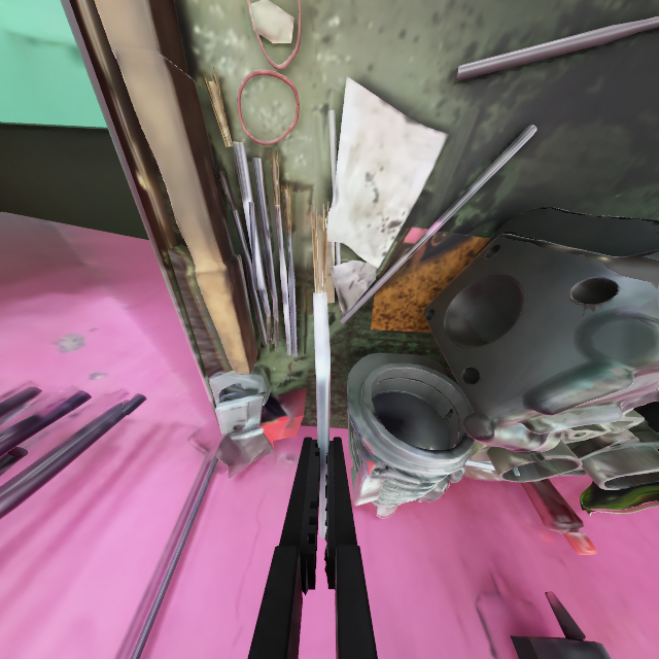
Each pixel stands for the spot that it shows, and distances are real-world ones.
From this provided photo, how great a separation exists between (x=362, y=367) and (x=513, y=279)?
128 millimetres

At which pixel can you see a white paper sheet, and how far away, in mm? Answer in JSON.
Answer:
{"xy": [370, 179], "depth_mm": 118}

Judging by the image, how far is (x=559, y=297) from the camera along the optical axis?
81 millimetres

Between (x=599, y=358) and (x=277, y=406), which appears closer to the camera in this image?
(x=599, y=358)

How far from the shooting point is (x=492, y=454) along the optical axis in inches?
7.71

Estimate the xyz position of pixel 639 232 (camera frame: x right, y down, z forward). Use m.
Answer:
(0.120, -0.038, 0.075)

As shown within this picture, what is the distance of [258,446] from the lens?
240 mm

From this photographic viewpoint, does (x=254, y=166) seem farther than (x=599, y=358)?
Yes

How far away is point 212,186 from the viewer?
0.376 feet

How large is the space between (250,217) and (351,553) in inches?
6.36

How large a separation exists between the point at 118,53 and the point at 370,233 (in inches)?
5.26

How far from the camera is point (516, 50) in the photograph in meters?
0.090

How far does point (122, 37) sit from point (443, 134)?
0.479 feet

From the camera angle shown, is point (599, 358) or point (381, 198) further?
point (381, 198)

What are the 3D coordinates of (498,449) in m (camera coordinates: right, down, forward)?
(0.165, 0.117, 0.190)

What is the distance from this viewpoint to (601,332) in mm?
69

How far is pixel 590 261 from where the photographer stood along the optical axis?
0.247ft

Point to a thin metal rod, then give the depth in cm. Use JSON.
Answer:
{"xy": [320, 301], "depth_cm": 6.2}

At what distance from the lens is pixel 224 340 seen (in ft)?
0.535
